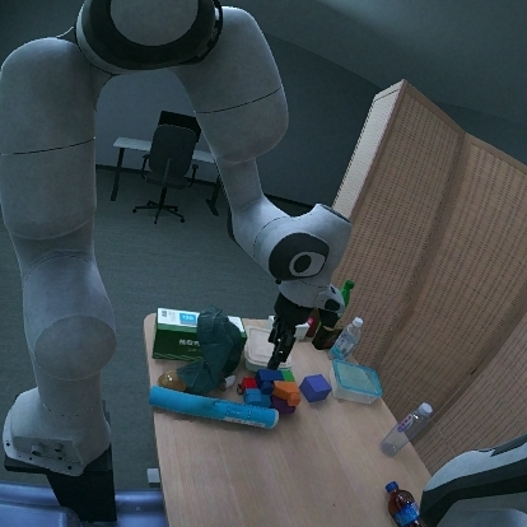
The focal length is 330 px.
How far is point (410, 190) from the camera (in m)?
1.127
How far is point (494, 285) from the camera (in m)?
1.183
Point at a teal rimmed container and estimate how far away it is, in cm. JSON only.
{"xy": [364, 377], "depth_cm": 92.0}
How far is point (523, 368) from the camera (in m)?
1.061
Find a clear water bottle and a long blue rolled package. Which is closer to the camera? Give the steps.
Clear water bottle: at (343, 341), depth ≈ 99.0 cm
Long blue rolled package: at (239, 414), depth ≈ 69.7 cm
Comparison: 69.7 < 99.0
Answer: long blue rolled package
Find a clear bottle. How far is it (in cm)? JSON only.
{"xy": [395, 446], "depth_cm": 72.3}
